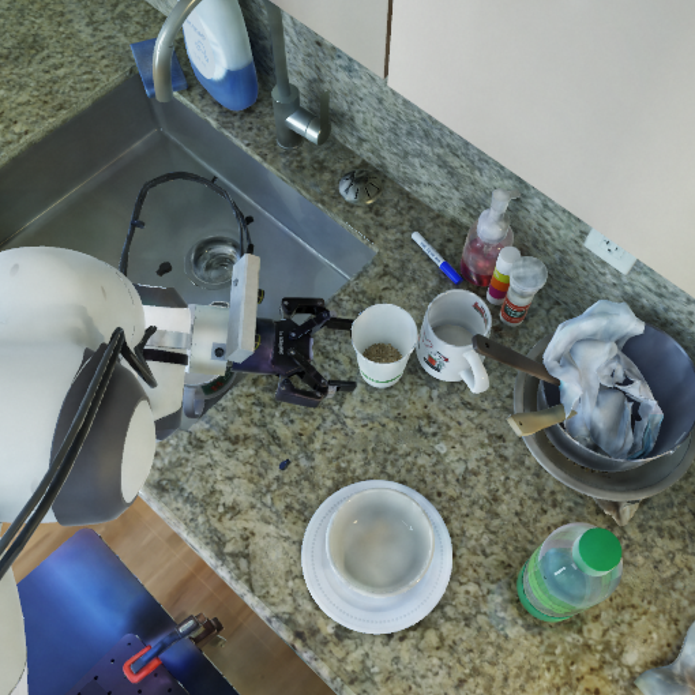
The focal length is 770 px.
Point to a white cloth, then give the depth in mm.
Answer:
(579, 346), 959 mm

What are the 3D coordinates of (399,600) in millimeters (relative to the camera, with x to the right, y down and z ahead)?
(65, 312, 948)

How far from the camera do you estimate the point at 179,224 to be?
4.610ft

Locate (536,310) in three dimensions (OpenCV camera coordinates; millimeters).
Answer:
(280, -56, 1131)

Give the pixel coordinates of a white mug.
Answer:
(457, 320)

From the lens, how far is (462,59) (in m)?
0.48

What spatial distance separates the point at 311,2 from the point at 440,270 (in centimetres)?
64.8

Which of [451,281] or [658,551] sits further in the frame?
[451,281]

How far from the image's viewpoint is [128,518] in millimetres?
1890

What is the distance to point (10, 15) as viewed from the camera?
4.572 ft

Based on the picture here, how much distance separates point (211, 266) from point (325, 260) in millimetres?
210

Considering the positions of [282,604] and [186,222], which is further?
[186,222]

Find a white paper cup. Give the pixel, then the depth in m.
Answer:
(371, 331), 1.060 m

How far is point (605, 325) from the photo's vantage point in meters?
0.96

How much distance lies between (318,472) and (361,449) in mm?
66

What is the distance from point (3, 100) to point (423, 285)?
30.48 inches

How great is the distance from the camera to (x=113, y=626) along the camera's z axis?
0.99 meters

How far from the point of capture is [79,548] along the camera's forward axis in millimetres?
1031

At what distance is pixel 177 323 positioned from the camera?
872 millimetres

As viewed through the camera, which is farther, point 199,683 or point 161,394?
point 199,683
